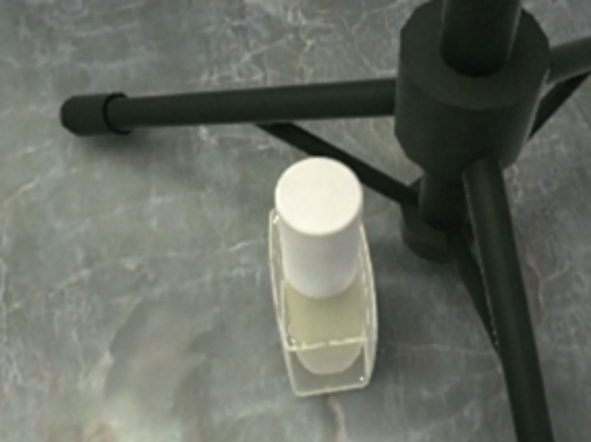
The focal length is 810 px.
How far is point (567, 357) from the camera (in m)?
0.20
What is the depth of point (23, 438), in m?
0.19
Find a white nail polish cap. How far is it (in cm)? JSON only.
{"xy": [320, 189], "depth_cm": 14.2}
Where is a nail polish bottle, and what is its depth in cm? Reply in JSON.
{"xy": [343, 362], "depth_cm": 17.5}
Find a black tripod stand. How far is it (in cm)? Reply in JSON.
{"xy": [490, 96], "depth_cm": 14.1}
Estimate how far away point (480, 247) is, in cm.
15.8
